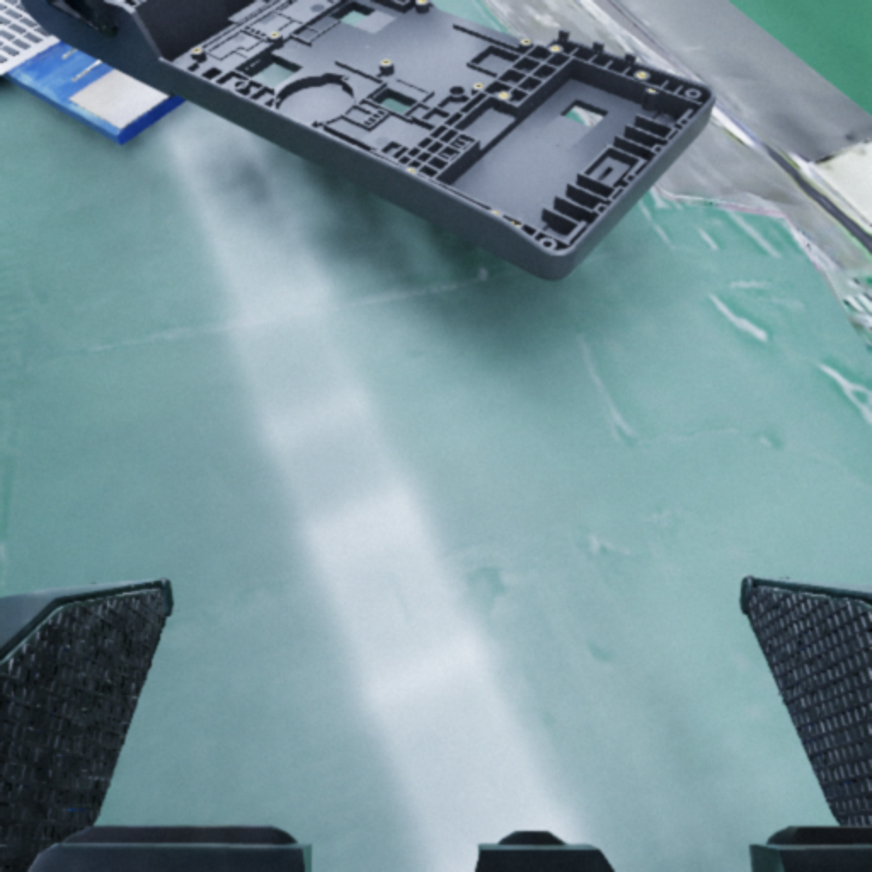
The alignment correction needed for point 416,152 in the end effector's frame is 7 mm left and 71 mm up.
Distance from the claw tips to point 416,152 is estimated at 120 mm.
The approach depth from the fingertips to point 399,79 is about 124 mm.
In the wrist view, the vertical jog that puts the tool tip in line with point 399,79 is 93 mm up.
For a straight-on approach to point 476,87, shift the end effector 9 mm right and 89 mm up.
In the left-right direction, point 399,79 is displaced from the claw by 12 mm left.
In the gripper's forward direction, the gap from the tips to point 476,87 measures 116 mm.
